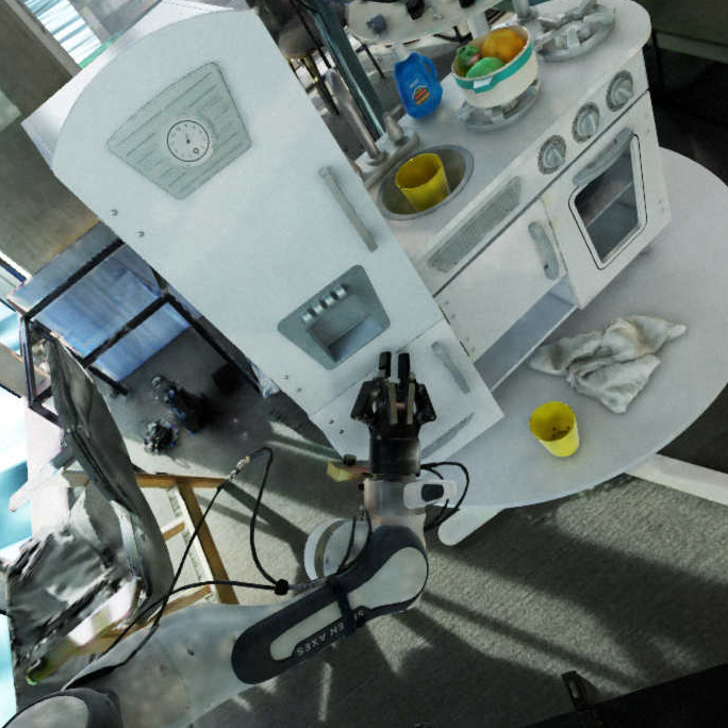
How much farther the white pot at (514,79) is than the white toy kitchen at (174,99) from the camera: 31.0 cm.
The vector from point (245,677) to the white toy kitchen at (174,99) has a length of 58.0 cm.
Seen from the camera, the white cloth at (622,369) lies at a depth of 108.6 cm.
